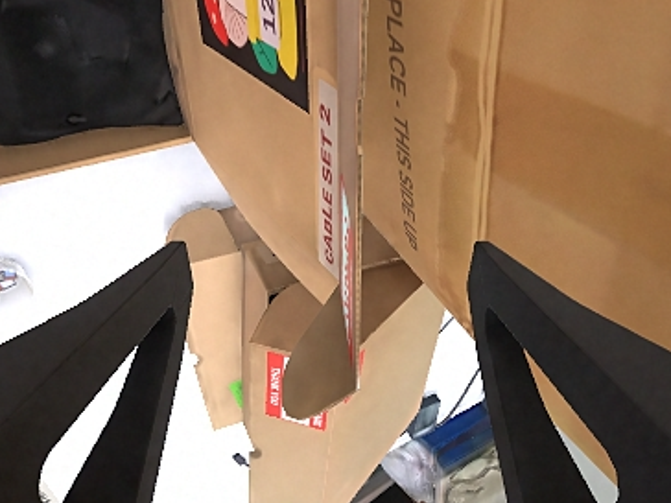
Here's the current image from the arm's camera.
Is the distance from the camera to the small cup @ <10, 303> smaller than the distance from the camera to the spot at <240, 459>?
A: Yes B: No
A
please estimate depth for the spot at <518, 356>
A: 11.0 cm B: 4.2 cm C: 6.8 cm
A
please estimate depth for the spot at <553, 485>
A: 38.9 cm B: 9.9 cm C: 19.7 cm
B
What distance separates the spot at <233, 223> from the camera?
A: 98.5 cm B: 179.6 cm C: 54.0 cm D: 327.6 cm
C
